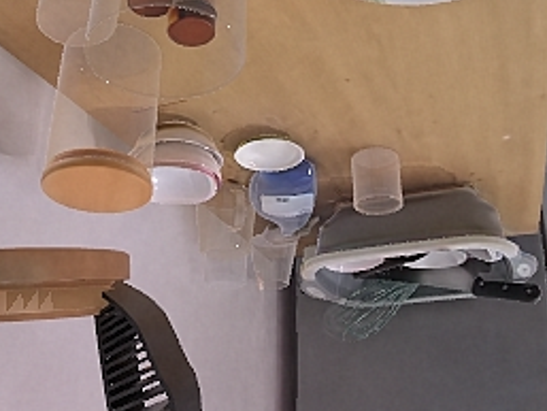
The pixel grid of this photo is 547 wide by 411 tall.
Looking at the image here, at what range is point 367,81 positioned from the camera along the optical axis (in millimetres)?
663

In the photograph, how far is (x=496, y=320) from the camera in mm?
1054

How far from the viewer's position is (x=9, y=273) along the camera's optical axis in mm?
154

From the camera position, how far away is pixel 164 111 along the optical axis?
717 mm

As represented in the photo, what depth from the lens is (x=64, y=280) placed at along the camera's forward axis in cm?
16.6

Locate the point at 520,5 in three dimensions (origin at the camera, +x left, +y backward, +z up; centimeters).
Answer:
(-23.0, -53.2, 19.1)

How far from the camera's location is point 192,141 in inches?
27.30

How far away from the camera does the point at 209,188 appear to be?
0.757m

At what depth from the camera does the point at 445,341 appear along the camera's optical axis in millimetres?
1075

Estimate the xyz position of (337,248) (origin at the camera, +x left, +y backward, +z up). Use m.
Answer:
(-0.093, -0.902, -0.061)

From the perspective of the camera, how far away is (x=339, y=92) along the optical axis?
683mm

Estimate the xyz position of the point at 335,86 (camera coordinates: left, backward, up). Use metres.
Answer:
(-0.068, -0.672, 0.131)
